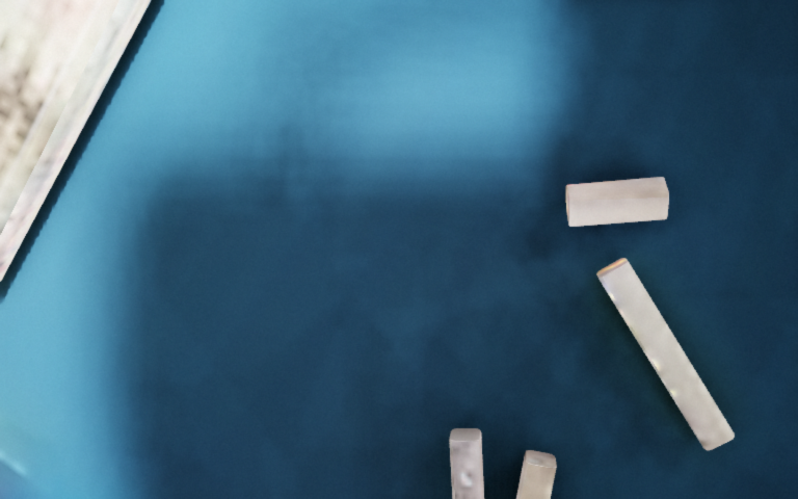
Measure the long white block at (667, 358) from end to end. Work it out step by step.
True size ≈ 2.5 cm
Edge pixels: (609, 264), (721, 444)
Size in pixels = √((721 - 609)² + (444 - 264)²) = 212 px
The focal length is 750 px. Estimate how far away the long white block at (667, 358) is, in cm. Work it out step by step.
Depth = focal length · true size / size in pixels = 750 · 2.5 / 212 = 8.8 cm
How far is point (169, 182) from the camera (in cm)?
9.6
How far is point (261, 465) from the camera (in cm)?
10.1
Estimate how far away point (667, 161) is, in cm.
8.6
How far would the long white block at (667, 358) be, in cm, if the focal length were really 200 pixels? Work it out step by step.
Depth = focal length · true size / size in pixels = 200 · 2.5 / 212 = 2.4 cm
